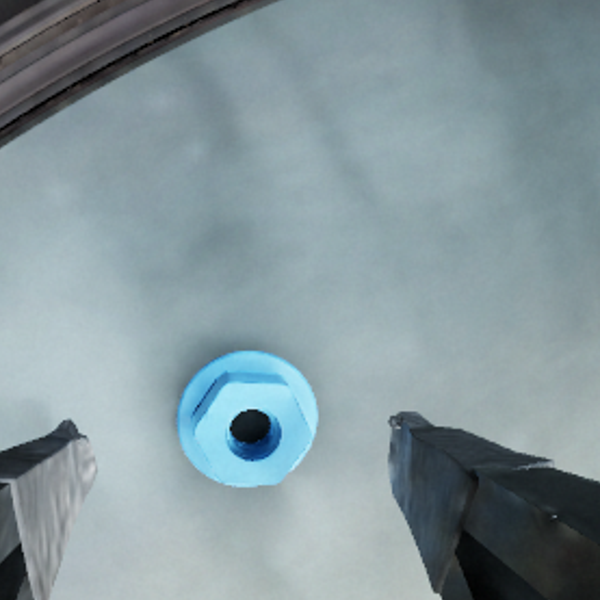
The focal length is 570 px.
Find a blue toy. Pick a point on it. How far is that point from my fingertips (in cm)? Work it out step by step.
Where the fingertips would meet: at (240, 437), depth ≈ 9.9 cm
Blue toy: at (267, 377), depth ≈ 13.1 cm
Ahead = object depth - fingertip depth = 13.1 - 9.9 = 3.2 cm
Right of the fingertips ≈ 0.7 cm
Down from the fingertips ≈ -0.9 cm
Distance = sqrt(ahead^2 + right^2 + down^2) = sqrt(3.2^2 + 0.7^2 + (-0.9)^2) = 3.4 cm
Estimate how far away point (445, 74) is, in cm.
12.9
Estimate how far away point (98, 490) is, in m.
0.14
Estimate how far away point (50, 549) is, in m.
0.08
